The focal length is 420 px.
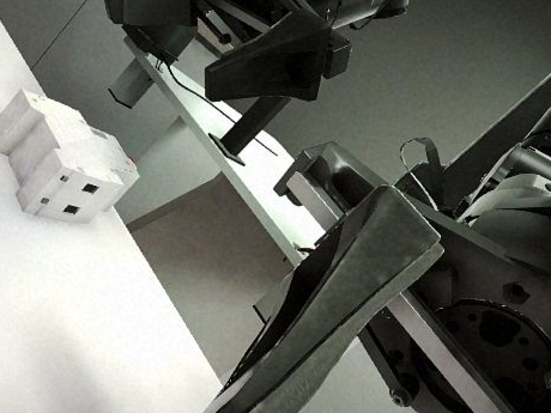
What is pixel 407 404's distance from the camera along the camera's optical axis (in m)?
0.126

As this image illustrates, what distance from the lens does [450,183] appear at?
19.11 inches

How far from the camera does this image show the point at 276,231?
598 millimetres

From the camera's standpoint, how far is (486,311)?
12.1cm

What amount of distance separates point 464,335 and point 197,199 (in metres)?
0.997

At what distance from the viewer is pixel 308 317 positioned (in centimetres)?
8.0

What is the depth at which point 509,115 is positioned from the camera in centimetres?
43.4

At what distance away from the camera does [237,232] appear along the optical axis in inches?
40.82

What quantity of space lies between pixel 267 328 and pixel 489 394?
0.201 ft

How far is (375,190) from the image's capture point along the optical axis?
0.102 meters

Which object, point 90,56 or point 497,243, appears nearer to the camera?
point 497,243

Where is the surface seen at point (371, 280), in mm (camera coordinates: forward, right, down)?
(89, 21, 16)

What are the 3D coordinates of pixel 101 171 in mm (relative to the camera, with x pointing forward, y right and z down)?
(255, -105, -21)

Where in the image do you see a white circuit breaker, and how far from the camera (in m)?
(53, 169), 0.231 m

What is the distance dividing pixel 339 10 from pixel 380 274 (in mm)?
279

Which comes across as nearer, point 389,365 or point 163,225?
point 389,365

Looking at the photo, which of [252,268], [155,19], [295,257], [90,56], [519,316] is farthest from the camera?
[90,56]

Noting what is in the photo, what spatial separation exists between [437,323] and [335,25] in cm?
27.8
